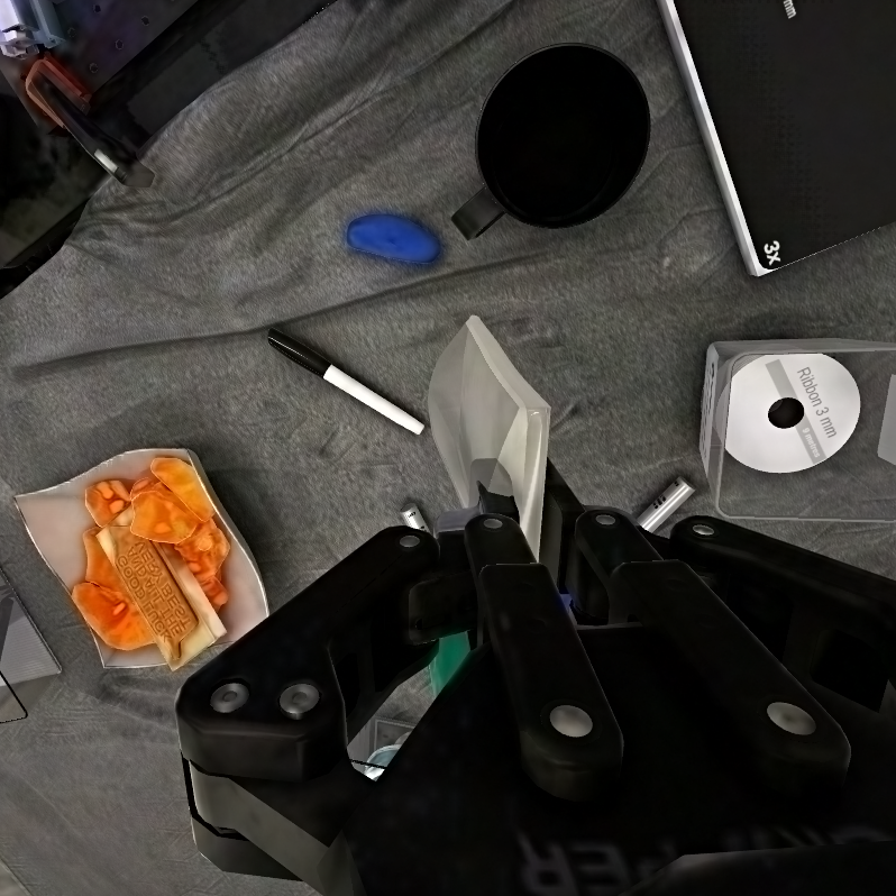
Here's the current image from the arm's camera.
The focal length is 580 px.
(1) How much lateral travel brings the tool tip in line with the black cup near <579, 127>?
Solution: right: 79 mm
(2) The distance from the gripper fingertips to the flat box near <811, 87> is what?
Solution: 322 mm
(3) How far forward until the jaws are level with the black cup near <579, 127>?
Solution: 219 mm
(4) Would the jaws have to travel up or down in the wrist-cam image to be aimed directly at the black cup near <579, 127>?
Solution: up
